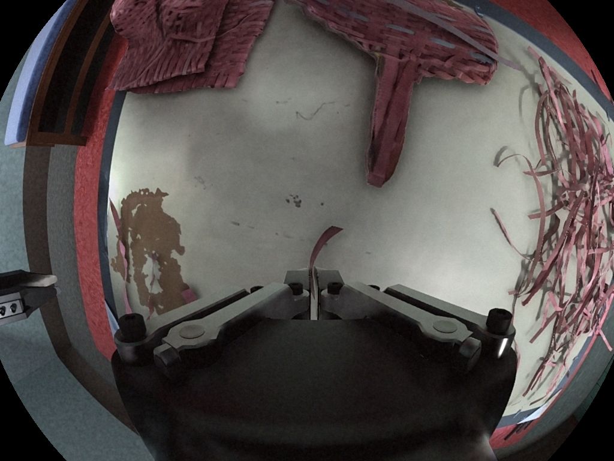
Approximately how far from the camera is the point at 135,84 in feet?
0.56

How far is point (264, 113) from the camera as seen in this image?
179 mm

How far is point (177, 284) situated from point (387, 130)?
25.1 centimetres

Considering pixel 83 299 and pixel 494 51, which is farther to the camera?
pixel 83 299

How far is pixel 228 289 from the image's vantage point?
0.06 m

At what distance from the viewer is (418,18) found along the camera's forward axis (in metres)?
0.12

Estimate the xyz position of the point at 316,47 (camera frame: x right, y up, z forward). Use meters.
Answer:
(0.009, 0.165, 0.162)

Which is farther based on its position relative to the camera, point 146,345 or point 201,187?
point 201,187

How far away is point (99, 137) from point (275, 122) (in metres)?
1.38

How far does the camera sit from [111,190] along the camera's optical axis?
22.3cm

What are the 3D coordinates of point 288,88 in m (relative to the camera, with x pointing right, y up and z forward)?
(-0.016, 0.123, 0.172)

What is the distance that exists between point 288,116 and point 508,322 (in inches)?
7.63

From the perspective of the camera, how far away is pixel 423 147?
0.16 m

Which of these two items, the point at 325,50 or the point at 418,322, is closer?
the point at 418,322

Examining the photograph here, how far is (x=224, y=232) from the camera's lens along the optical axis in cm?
20.2

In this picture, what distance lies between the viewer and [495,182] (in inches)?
6.13

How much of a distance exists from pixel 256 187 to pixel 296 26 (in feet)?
0.55
